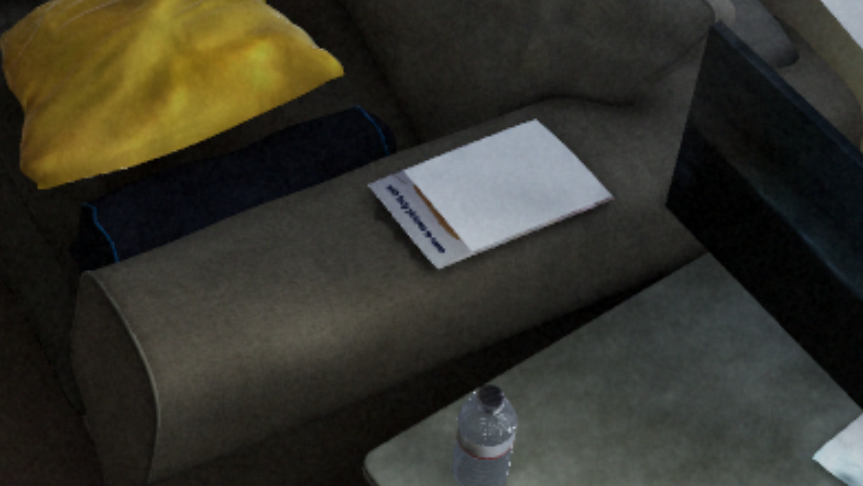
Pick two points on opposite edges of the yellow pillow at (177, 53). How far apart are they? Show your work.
True size ≈ 35.5 cm
Edge pixels: (22, 106), (288, 17)
Apparent size = √((288 − 22)² + (106 − 17)²) = 280 px
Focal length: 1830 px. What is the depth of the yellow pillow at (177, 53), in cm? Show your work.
Distance from the camera = focal length × true size ÷ apparent size = 1830 × 35.5 ÷ 280 = 232.0 cm
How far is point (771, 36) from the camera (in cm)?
228.8
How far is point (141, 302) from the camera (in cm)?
196.1
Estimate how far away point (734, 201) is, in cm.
194.9
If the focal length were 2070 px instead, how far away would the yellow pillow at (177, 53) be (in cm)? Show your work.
Distance from the camera = focal length × true size ÷ apparent size = 2070 × 35.5 ÷ 280 = 262.4 cm
